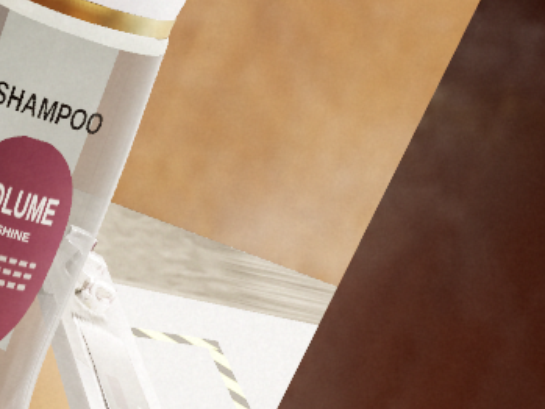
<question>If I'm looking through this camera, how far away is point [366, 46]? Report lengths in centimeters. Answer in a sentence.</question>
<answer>The z-distance from the camera to point [366, 46] is 76.0 centimeters.</answer>
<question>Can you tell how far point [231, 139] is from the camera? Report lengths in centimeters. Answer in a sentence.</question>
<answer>Along the camera's viewing axis, point [231, 139] is 78.0 centimeters out.</answer>
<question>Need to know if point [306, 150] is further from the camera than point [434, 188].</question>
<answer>Yes</answer>
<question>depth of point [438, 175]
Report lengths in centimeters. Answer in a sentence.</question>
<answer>From the lens, point [438, 175] is about 32.1 centimeters away.</answer>
